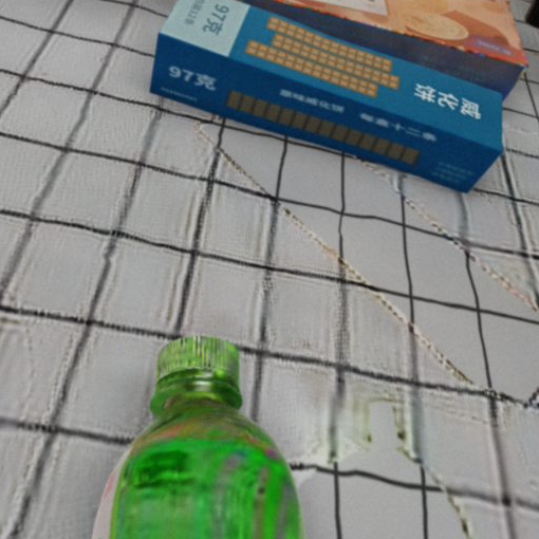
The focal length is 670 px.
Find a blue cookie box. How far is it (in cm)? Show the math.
Location: (249, 45)
Edges: (157, 34), (503, 149)
Apparent span = sqrt((503 - 157)^2 + (149 - 34)^2) = 365 px
True span: about 20.3 cm
Depth = focal length * true span / apparent span = 670 * 20.3 / 365 = 37.3 cm
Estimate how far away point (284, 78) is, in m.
0.367
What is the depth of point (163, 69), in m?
0.377
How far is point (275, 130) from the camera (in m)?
0.399
